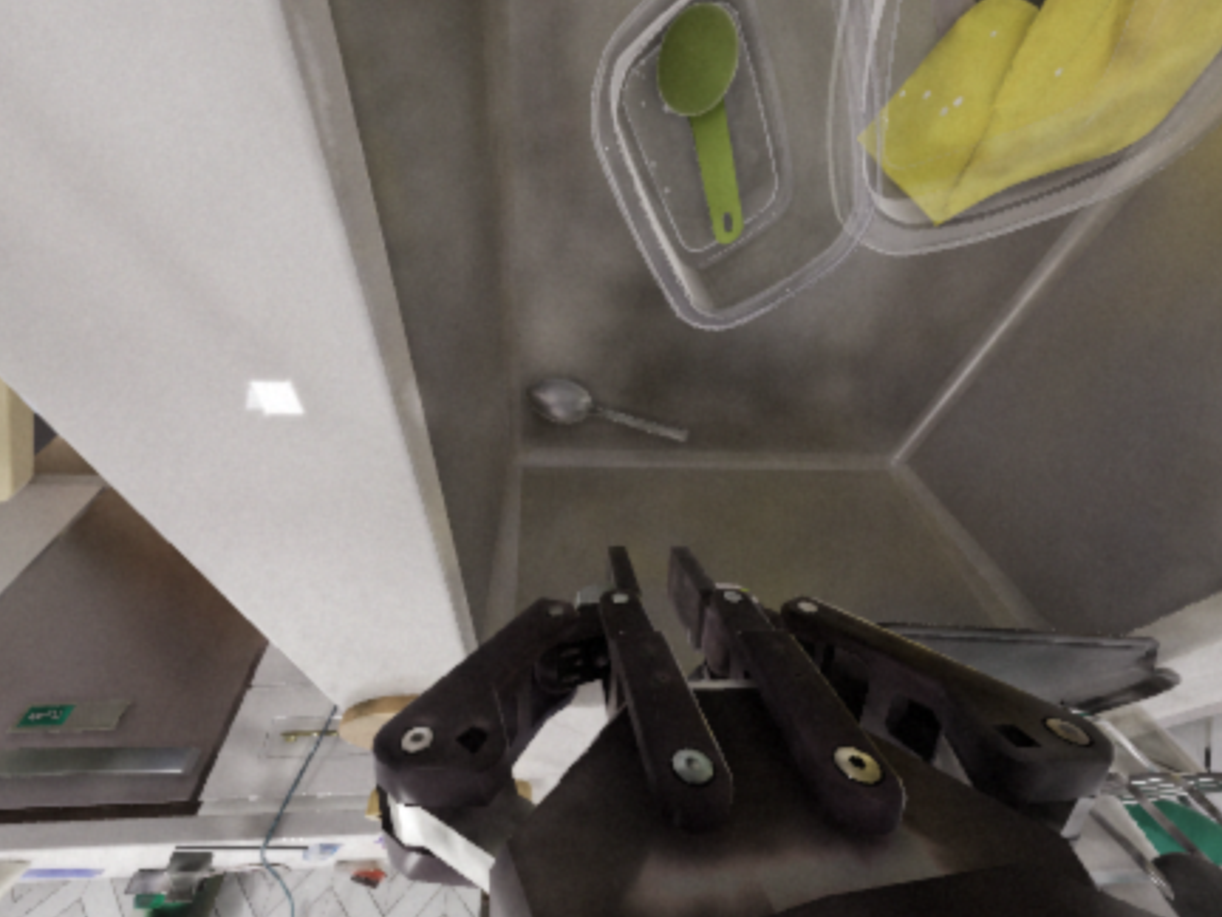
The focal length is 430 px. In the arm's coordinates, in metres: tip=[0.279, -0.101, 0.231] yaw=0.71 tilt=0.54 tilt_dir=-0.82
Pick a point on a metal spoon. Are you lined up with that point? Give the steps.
Metal spoon: pixel (578, 403)
Where the gripper would land: (596, 308)
Gap right in the image: about -0.011 m
Gap up in the image: about -0.076 m
Image right, in the arm's axes = (cos(yaw), sin(yaw)) = (cos(0.71), sin(0.71)) = (0.758, 0.652)
Image up, in the arm's axes = (-sin(yaw), cos(yaw)) = (-0.652, 0.758)
Move = gap right * image right + gap up * image up = -0.011 * (0.758, 0.652) + (-0.076) * (-0.652, 0.758) = (0.041, -0.065) m
Goal = tip + move = (0.279, -0.101) + (0.041, -0.065) = (0.320, -0.166) m
Distance to move = sqrt(0.041^2 + (-0.065)^2) = 0.077 m
Lined up (within 0.02 m)? 0.077 >= 0.02, so no
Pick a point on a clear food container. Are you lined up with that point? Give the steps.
Clear food container: pixel (804, 117)
Where the gripper would land: (596, 308)
Gap right in the image: about 0.104 m
Gap up in the image: about 0.113 m
Image right, in the arm's axes = (cos(yaw), sin(yaw)) = (cos(0.71), sin(0.71)) = (0.758, 0.652)
Image up, in the arm's axes = (-sin(yaw), cos(yaw)) = (-0.652, 0.758)
Move = gap right * image right + gap up * image up = 0.104 * (0.758, 0.652) + 0.113 * (-0.652, 0.758) = (0.005, 0.153) m
Goal = tip + move = (0.279, -0.101) + (0.005, 0.153) = (0.284, 0.052) m
Distance to move = sqrt(0.005^2 + 0.153^2) = 0.153 m
Lined up (within 0.02 m)? 0.153 >= 0.02, so no
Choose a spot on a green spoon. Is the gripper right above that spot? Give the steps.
Green spoon: pixel (697, 89)
Where the gripper would land: (596, 308)
Gap right in the image: about 0.043 m
Gap up in the image: about 0.122 m
Image right, in the arm's axes = (cos(yaw), sin(yaw)) = (cos(0.71), sin(0.71)) = (0.758, 0.652)
Image up, in the arm's axes = (-sin(yaw), cos(yaw)) = (-0.652, 0.758)
Move = gap right * image right + gap up * image up = 0.043 * (0.758, 0.652) + 0.122 * (-0.652, 0.758) = (-0.047, 0.121) m
Goal = tip + move = (0.279, -0.101) + (-0.047, 0.121) = (0.232, 0.020) m
Distance to move = sqrt((-0.047)^2 + 0.121^2) = 0.130 m
Lined up (within 0.02 m)? 0.130 >= 0.02, so no
